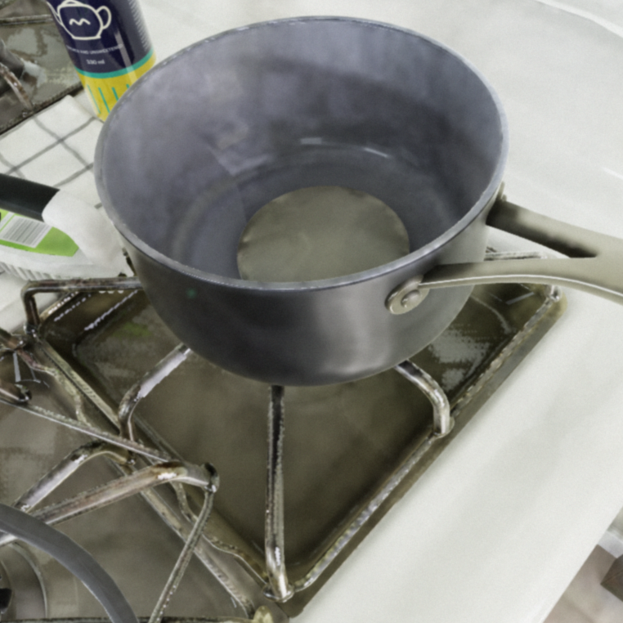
I'd like the distance from the camera to the grate @ (101, 497).
A: 21.2 cm
B: 39.3 cm
C: 73.0 cm
Answer:
A
I'd like the distance from the camera to the pot @ (289, 112).
A: 33.2 cm
B: 111.8 cm
C: 74.5 cm
D: 49.7 cm
Answer:
A
I'd like the distance from the camera to pixel (550, 32).
A: 32.6 cm
B: 64.1 cm
Answer:
A
I'd like the distance from the camera to pixel (420, 102).
A: 63.0 cm
B: 14.1 cm
C: 133.1 cm
D: 29.8 cm
Answer:
D
I'd like the distance from the camera to pixel (320, 257).
A: 64.5 cm
B: 29.6 cm
C: 140.3 cm
Answer:
B
